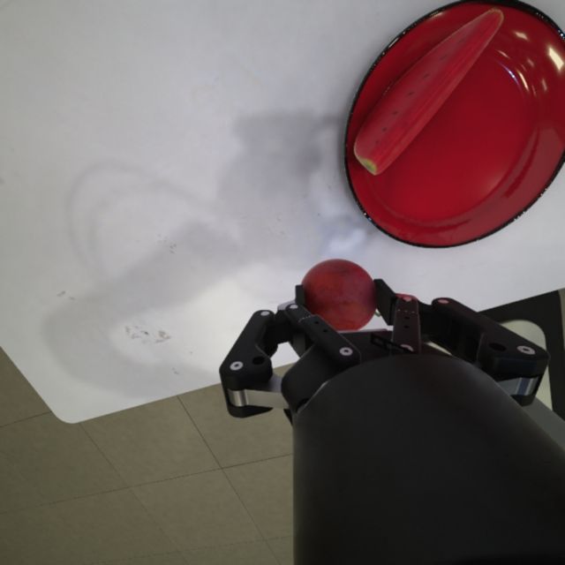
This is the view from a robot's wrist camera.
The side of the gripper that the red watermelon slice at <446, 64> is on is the right.
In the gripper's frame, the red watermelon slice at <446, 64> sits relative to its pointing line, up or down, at 7.1 in up.
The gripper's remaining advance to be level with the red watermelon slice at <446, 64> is 3.6 in.
